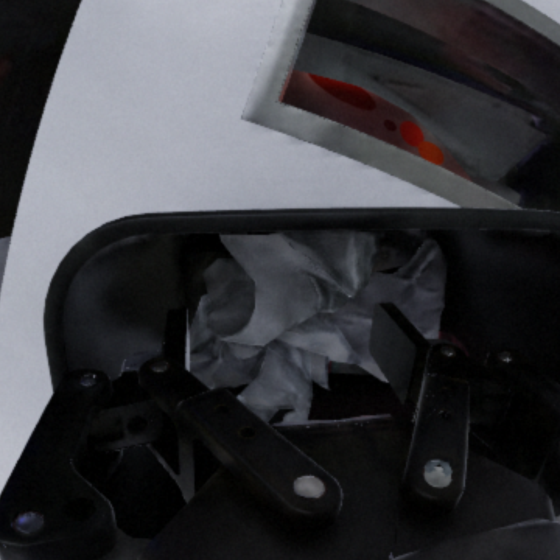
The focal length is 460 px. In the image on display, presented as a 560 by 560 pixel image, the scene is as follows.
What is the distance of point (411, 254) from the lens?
0.923 ft

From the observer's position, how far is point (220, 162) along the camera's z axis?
0.275 m

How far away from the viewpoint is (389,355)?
15.7 centimetres

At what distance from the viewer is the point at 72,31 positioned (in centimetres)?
25.2

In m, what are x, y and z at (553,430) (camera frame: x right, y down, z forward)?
(0.072, 0.037, 0.100)

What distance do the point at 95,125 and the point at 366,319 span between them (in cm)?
20.4

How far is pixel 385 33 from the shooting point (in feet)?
1.655

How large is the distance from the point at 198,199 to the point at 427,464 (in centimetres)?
23.1

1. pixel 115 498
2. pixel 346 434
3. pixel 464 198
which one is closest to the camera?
pixel 346 434

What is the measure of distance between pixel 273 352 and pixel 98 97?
0.195m

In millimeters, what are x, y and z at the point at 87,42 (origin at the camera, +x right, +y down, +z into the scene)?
(-120, -160, 255)

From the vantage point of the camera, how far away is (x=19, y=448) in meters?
0.311

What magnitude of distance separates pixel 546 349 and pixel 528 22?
0.784ft

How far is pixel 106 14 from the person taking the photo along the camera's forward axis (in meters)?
0.252

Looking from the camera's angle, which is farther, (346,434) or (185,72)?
(185,72)

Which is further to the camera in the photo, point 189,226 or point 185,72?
point 185,72

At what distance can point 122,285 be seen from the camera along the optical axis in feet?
0.585
